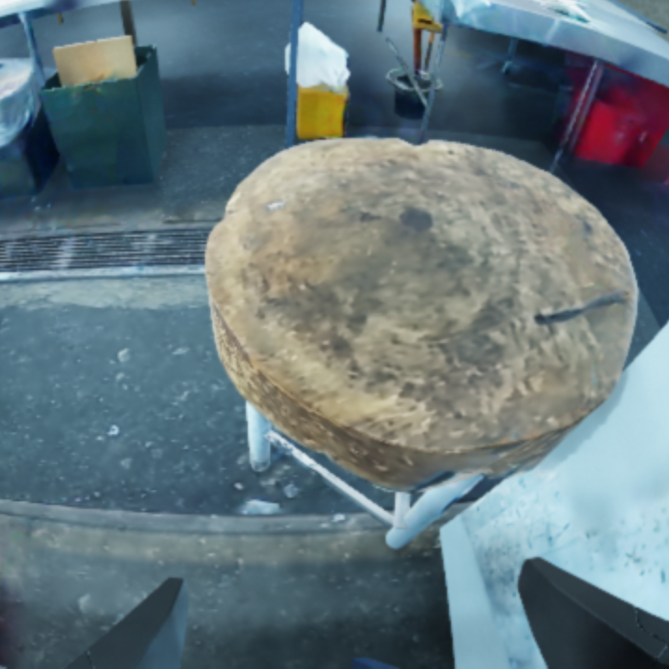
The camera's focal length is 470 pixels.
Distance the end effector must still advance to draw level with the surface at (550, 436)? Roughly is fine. approximately 0.25 m
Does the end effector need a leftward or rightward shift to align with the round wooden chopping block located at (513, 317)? right
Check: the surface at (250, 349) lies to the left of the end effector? yes
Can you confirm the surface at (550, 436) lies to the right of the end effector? yes
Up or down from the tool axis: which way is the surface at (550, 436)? down
